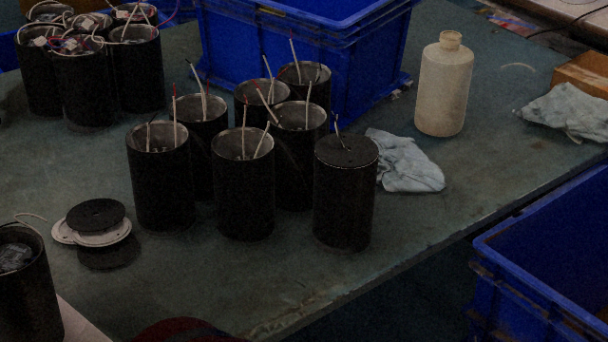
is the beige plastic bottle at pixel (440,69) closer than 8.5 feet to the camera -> Yes
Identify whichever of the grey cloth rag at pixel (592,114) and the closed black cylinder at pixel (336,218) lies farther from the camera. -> The grey cloth rag
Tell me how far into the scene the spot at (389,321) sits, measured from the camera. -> 7.0 feet
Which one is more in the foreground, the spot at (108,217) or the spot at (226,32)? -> The spot at (108,217)
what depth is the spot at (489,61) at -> 5.6 feet
